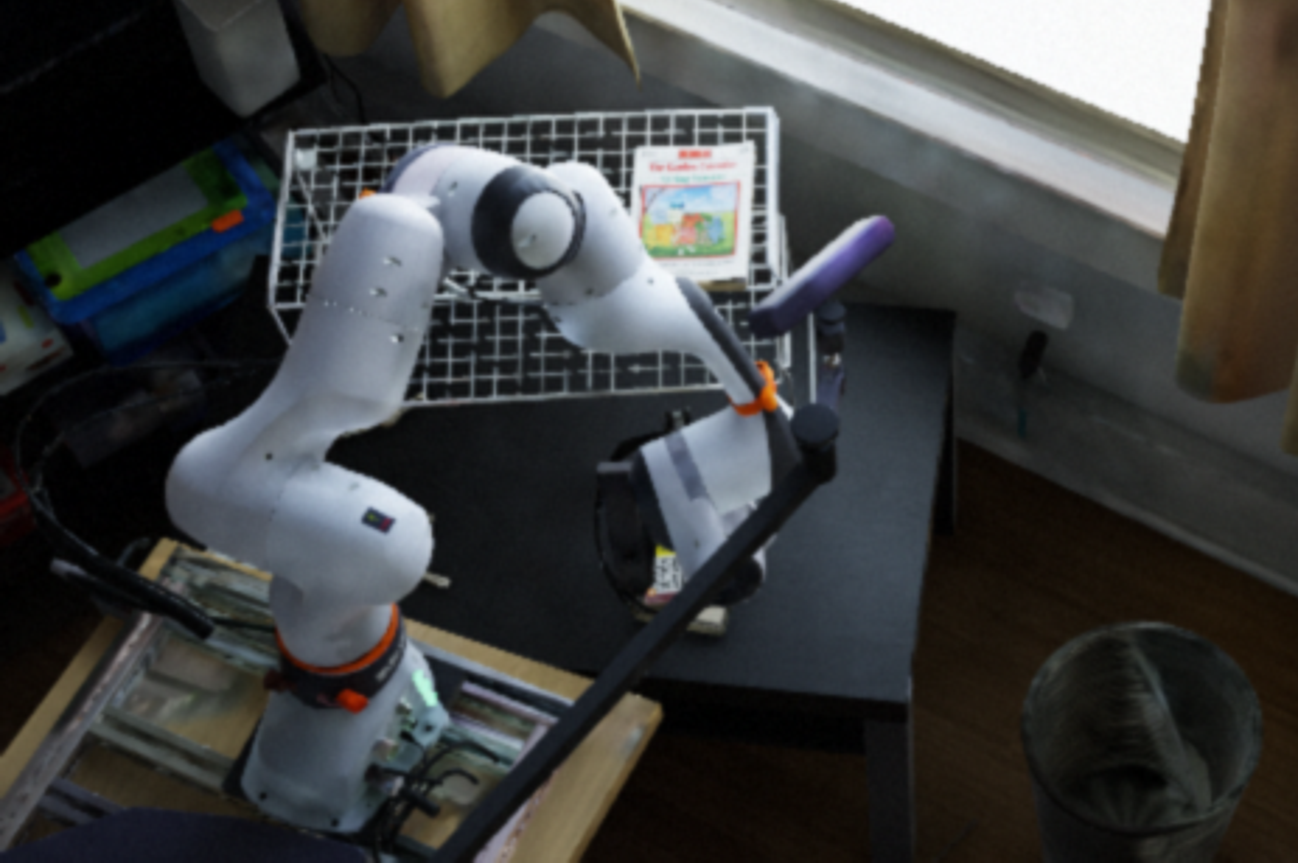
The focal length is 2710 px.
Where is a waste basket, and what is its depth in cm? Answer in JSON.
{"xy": [1105, 735], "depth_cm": 338.5}
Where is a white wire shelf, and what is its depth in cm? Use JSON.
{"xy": [292, 163], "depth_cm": 309.4}
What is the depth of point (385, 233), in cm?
239.3
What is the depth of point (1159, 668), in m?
3.263
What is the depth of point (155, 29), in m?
3.564
